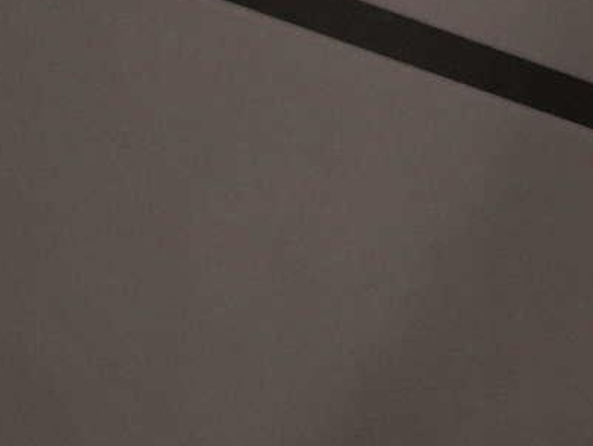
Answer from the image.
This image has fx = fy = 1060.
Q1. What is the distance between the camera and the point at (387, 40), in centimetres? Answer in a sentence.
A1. The camera sees the point at (387, 40) at a depth of 7.7cm.

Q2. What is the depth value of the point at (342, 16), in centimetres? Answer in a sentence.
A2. The point at (342, 16) appears at a camera distance of 7.7cm.

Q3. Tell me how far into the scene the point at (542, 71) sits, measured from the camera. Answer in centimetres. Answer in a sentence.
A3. The point at (542, 71) sits 7.9cm from the camera.

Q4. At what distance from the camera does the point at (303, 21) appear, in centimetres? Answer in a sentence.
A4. The point at (303, 21) lies at roughly 7.7cm from the camera.

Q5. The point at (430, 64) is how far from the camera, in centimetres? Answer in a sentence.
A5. The z-distance from the camera to the point at (430, 64) is 7.8cm.

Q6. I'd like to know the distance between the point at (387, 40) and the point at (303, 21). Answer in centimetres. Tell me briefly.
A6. Straight-line distance, the point at (387, 40) to the point at (303, 21): 0.6cm.

